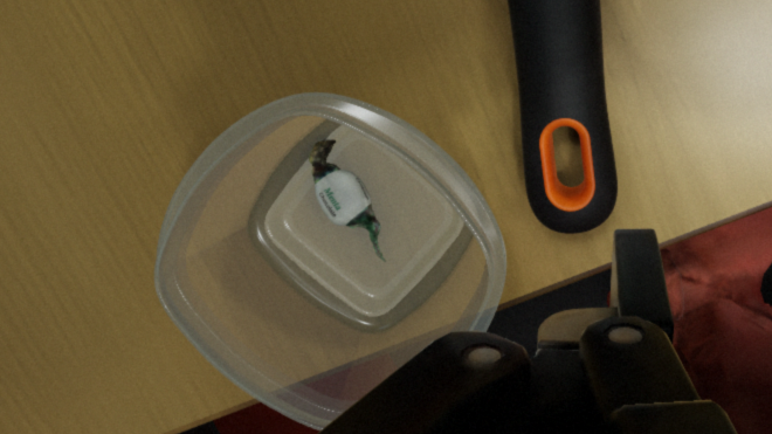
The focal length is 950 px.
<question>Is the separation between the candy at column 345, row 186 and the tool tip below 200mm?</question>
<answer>no</answer>
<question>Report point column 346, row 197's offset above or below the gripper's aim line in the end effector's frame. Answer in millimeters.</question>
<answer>68mm down</answer>
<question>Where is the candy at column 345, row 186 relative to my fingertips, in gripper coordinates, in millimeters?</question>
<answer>123mm left, 64mm down and 214mm forward</answer>
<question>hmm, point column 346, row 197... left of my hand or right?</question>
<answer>left</answer>
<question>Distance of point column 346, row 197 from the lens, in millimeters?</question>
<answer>399mm</answer>
